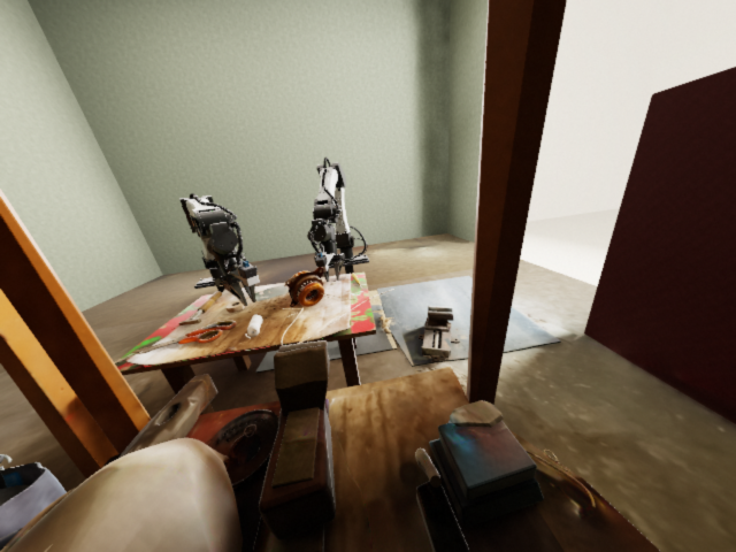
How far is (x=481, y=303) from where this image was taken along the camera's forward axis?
0.356 metres

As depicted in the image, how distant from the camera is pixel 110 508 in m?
0.249

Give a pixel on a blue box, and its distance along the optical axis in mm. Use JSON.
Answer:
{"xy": [508, 504], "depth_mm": 281}

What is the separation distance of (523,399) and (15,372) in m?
1.213

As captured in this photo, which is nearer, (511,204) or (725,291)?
(511,204)

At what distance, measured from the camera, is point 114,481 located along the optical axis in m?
0.271

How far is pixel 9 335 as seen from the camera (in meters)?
0.420

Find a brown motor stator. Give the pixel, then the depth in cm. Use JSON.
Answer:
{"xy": [304, 288], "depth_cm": 63.3}

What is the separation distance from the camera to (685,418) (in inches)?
22.30

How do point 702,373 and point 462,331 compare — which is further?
point 462,331

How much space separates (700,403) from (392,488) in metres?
0.907

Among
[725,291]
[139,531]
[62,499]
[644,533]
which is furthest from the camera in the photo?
[725,291]

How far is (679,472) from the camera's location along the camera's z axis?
472mm

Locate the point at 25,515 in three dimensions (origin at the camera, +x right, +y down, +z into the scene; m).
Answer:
(-0.483, 0.338, 0.308)

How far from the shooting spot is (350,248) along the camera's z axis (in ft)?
3.491

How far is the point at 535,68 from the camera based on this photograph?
243 mm

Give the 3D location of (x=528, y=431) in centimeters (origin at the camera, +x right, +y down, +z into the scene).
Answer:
(42.7, 41.5, 58.0)

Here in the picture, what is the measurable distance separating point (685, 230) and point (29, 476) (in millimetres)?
1461

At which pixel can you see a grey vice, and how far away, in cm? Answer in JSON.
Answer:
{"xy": [437, 338], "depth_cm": 91.2}

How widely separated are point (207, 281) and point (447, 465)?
1168 millimetres
